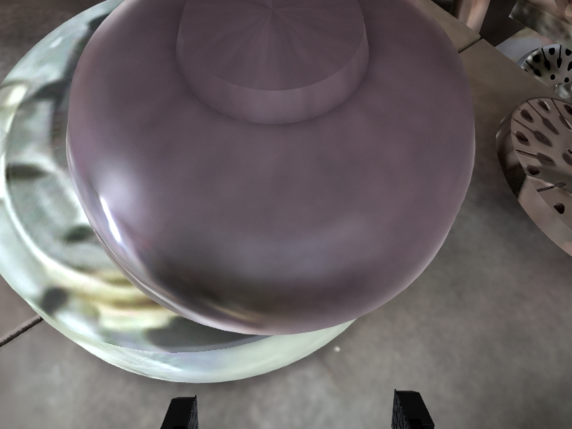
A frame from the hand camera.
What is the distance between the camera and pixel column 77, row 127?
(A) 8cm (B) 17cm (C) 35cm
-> B
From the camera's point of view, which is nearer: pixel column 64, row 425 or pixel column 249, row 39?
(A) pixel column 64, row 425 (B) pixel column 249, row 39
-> B
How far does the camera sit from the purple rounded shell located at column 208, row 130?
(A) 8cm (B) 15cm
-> B
